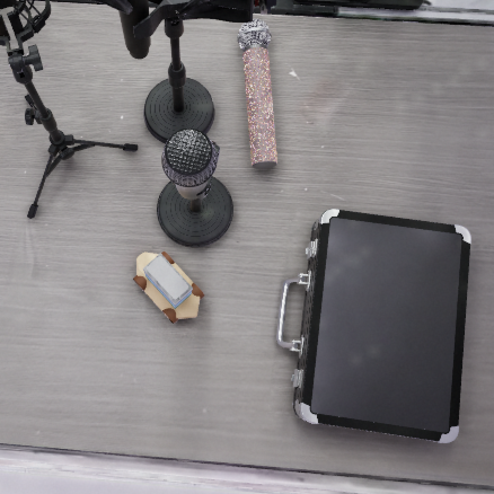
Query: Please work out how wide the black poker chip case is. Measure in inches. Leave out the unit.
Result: 9.8
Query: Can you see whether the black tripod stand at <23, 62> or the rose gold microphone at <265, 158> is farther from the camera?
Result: rose gold microphone
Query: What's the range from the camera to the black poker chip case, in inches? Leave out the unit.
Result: 34.2
